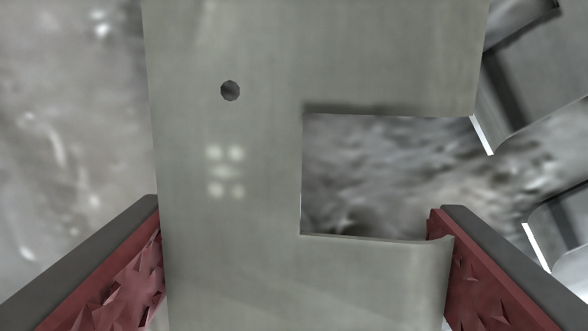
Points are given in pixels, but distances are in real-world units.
The spot at (462, 277) is how far from the spot at (507, 198)? Roughly is fine.
Answer:
5 centimeters
Distance of the spot at (462, 277) from the lens? Roughly is fine.
Answer:
6 centimeters
From this vantage point, how far off is the spot at (547, 119)? Roughly is fine.
Answer:
8 centimeters
Is the spot at (507, 198) more than 4.1 centimeters from where the picture was taken? Return a boolean.
Answer:
true
Taking depth into account, what's the distance between the spot at (416, 168) and the spot at (560, 60)? Roughly is fine.
Answer:
4 centimeters
distance from camera to the spot at (416, 168)? Roughly is fine.
Answer:
9 centimeters
